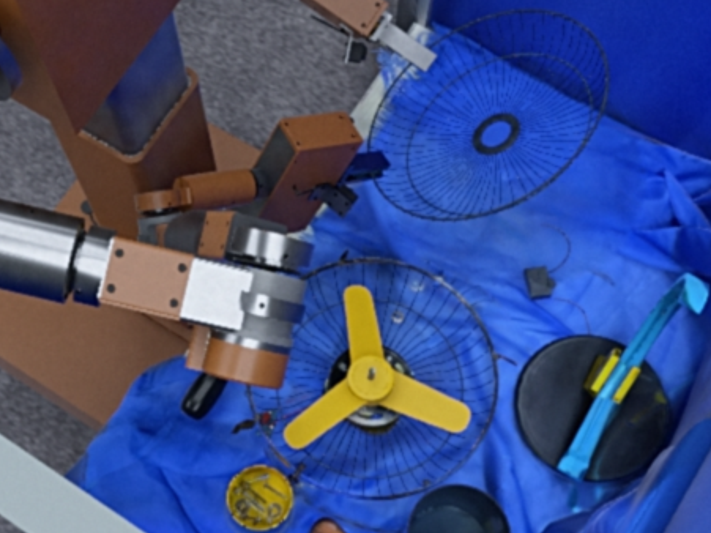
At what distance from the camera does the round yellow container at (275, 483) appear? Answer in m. 1.28m, roughly.
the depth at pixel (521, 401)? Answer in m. I'd say 1.31m.
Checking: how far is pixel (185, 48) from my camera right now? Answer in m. That's 2.34m.
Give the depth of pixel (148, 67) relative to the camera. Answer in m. Somewhere near 1.15m.
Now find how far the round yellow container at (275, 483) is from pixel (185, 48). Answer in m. About 1.32m apart.
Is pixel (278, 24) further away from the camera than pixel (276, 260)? yes
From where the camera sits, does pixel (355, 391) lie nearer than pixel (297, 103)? yes
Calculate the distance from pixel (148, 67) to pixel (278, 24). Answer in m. I'd say 1.26m.
